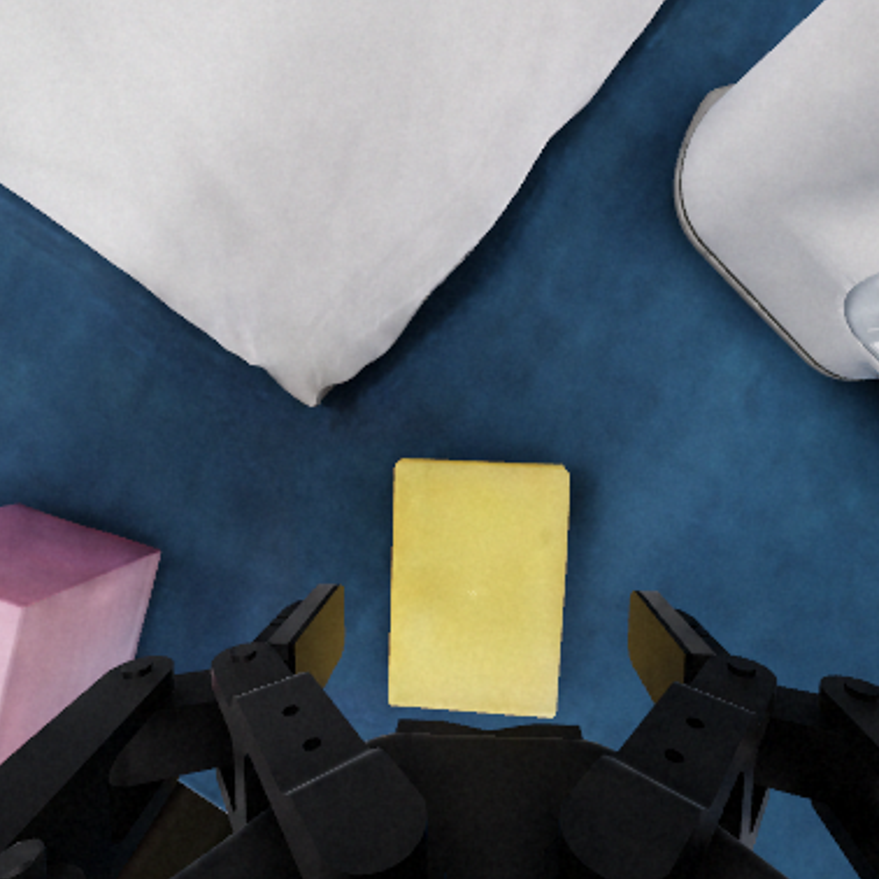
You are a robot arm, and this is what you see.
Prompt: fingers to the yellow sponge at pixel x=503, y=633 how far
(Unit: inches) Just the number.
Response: 1.7

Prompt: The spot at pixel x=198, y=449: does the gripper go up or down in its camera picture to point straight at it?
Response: up

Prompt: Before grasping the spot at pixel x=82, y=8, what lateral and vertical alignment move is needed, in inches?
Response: 6.1 left, 8.5 up

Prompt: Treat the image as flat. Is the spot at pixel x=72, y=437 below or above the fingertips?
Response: above

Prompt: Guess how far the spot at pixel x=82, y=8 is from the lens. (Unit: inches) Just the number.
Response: 7.0

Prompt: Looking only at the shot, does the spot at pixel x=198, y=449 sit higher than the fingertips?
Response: yes

